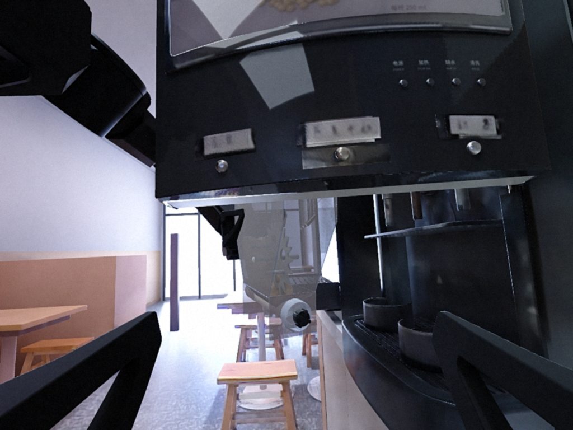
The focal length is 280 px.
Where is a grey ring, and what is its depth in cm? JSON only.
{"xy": [379, 313], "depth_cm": 40.8}
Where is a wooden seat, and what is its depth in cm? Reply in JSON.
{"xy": [239, 377], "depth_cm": 155.3}
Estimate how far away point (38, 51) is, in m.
0.266
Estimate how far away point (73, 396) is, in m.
0.063
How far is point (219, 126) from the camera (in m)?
0.192
